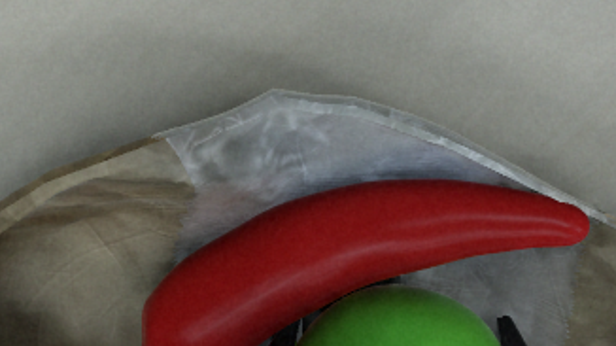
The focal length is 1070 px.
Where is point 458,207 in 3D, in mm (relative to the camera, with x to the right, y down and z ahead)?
(28, 6, 195)

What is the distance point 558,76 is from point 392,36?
36mm

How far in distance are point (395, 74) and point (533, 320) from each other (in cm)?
5.9

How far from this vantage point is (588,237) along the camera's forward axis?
204 mm

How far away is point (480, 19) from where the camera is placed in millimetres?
218

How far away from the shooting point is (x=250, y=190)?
195 mm

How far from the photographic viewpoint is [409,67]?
0.219m

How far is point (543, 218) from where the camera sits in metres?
0.193

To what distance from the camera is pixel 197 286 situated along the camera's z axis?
0.204 meters

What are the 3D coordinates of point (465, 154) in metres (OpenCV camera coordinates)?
(0.028, -0.003, 0.191)

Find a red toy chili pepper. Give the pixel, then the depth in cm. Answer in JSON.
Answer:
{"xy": [246, 282], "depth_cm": 20.1}

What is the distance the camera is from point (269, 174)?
193 millimetres

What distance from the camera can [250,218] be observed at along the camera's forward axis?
0.685ft

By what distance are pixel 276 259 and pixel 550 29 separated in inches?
2.94
